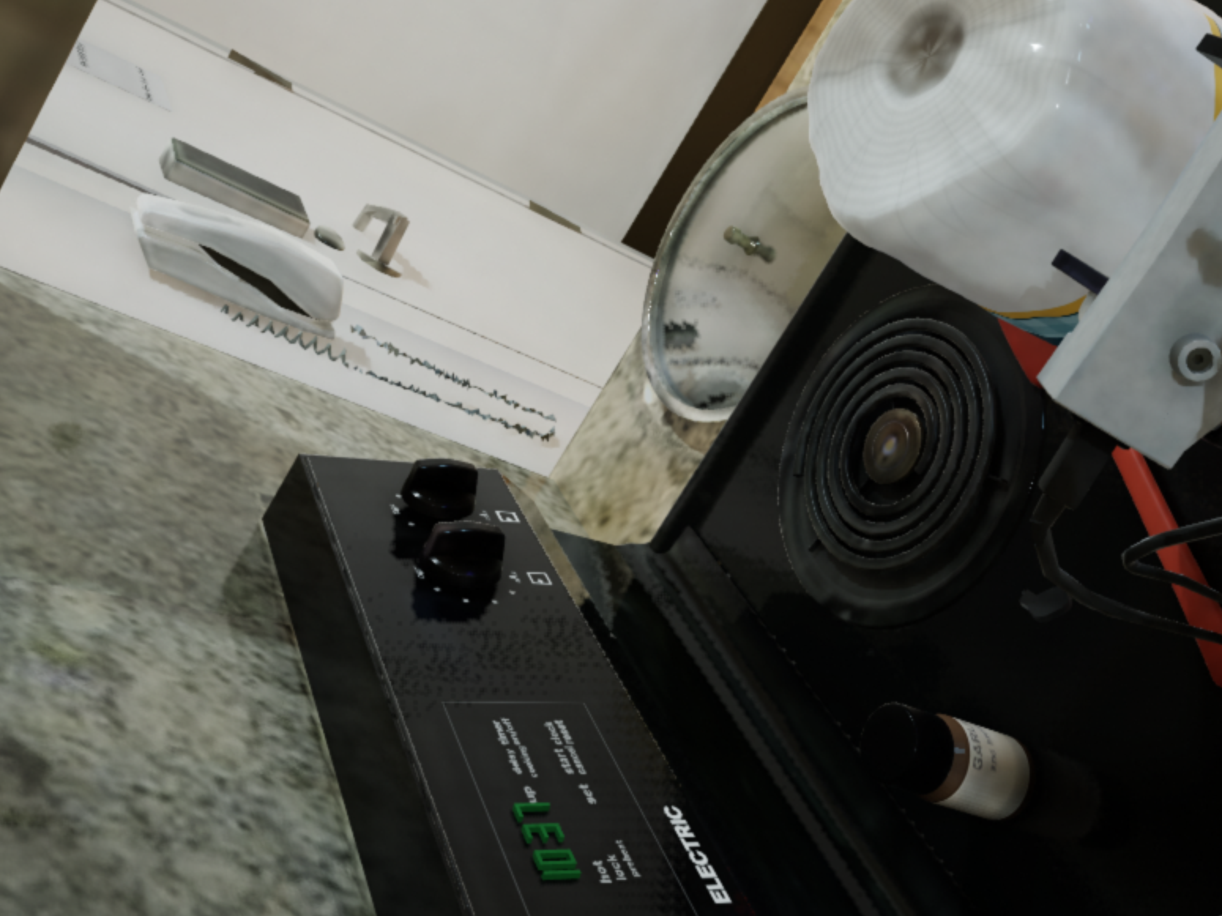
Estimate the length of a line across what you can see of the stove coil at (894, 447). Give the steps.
Real size ≈ 16.1 cm
Endpoints: (839, 559), (954, 328)
Size in the image = √((954 - 839)² + (559 - 328)²) = 258 px
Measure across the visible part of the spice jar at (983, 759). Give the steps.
Real size ≈ 4.3 cm
Endpoints: (967, 813), (992, 730)
Size in the image = √((992 - 967)² + (813 - 730)²) = 87 px
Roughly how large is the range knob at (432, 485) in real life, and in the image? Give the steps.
Real size ≈ 4.6 cm
Endpoints: (405, 481), (475, 493)
Size in the image = √((475 - 405)² + (493 - 481)²) = 71 px
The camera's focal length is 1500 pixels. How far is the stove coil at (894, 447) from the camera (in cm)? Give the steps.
Distance = focal length · real size / size in the image = 1500 · 16.1 / 258 = 93.6 cm
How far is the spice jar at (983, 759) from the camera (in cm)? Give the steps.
Distance = focal length · real size / size in the image = 1500 · 4.3 / 87 = 74.1 cm
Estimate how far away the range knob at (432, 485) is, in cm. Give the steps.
Distance = focal length · real size / size in the image = 1500 · 4.6 / 71 = 97.2 cm
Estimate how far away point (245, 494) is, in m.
1.014
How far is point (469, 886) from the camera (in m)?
0.653
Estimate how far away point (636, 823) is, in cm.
72.3
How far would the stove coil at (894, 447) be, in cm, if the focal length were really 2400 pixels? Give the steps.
Distance = focal length · real size / size in the image = 2400 · 16.1 / 258 = 149.8 cm
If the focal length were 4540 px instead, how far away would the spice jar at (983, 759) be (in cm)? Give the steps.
Distance = focal length · real size / size in the image = 4540 · 4.3 / 87 = 224.4 cm
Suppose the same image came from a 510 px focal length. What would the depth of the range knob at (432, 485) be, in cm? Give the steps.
Distance = focal length · real size / size in the image = 510 · 4.6 / 71 = 33.0 cm
